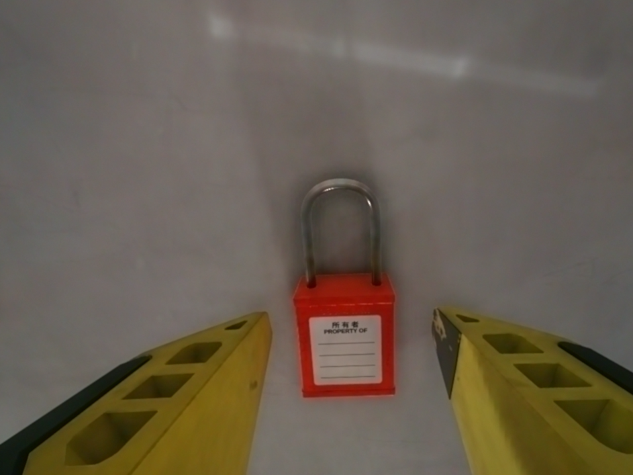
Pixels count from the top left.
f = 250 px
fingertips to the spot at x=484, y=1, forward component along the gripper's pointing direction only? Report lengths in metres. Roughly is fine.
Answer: 0.04 meters or so.
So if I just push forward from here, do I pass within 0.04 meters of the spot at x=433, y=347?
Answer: No
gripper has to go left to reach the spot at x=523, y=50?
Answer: No
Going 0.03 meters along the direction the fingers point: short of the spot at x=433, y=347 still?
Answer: No
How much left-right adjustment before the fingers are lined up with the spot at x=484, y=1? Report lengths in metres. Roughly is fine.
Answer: About 0.05 meters right, I think.
